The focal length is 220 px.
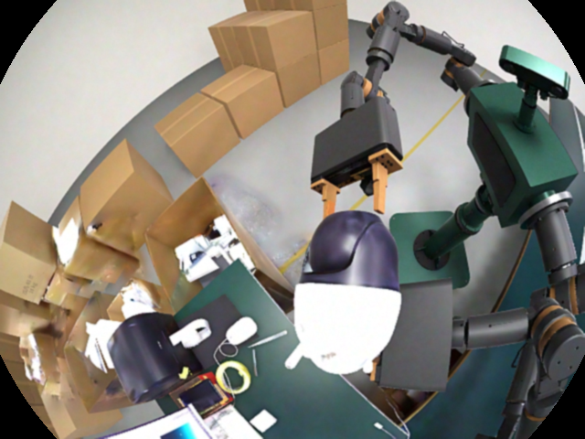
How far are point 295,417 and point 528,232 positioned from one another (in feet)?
3.75

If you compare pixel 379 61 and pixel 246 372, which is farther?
pixel 246 372

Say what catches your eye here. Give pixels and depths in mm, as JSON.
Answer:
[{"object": "label printer", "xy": [141, 343], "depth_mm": 447}, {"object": "white label roll", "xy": [187, 331], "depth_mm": 560}, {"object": "yellow tape roll", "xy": [245, 384], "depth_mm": 519}, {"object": "black phone", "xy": [201, 392], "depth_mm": 470}]

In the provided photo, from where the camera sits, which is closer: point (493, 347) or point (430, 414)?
point (430, 414)

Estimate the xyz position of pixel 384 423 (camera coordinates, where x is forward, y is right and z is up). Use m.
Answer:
(0.415, 0.271, -0.602)

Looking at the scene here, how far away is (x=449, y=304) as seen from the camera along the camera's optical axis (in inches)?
7.67

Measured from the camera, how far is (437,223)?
1174 millimetres

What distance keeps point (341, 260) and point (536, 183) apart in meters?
0.45

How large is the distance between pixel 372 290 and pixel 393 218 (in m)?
1.20

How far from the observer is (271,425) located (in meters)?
0.45

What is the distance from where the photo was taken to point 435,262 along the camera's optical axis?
3.476 ft

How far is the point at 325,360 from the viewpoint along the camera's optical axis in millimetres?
176

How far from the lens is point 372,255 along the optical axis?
0.625 ft

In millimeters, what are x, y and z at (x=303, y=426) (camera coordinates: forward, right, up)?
(452, 31, -611)

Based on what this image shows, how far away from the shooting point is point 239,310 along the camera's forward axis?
0.64 metres

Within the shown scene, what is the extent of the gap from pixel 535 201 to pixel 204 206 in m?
1.39

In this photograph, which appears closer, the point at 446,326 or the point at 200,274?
the point at 446,326

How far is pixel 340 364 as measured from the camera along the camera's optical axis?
0.561 ft
